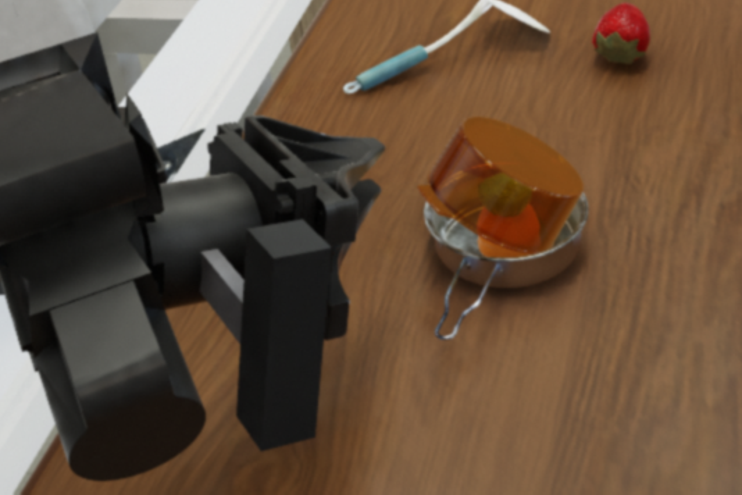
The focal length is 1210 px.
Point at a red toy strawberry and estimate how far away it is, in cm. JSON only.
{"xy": [613, 32], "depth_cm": 87.1}
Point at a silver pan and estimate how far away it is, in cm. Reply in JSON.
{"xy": [450, 249], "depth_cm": 70.2}
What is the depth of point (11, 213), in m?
0.458
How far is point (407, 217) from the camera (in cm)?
77.8
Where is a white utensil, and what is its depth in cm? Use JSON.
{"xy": [407, 63], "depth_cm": 91.4}
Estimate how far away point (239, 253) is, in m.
0.542
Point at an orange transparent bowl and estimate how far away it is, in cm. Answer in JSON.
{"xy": [539, 182], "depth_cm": 68.2}
